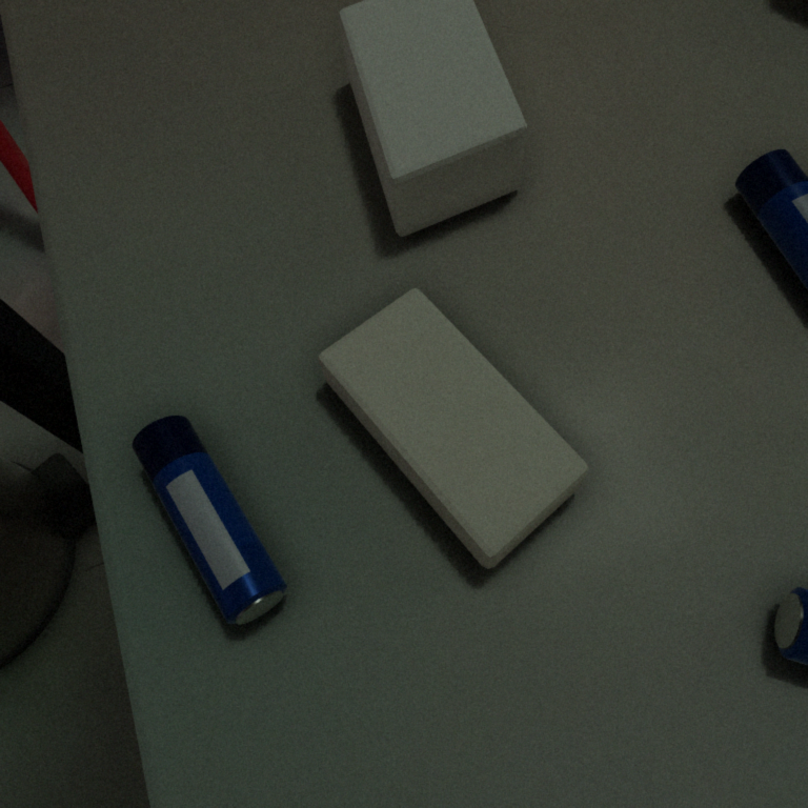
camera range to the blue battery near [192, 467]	6 inches.
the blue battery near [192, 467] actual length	2 inches.
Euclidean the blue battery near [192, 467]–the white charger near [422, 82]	5 inches.
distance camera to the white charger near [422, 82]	7 inches.
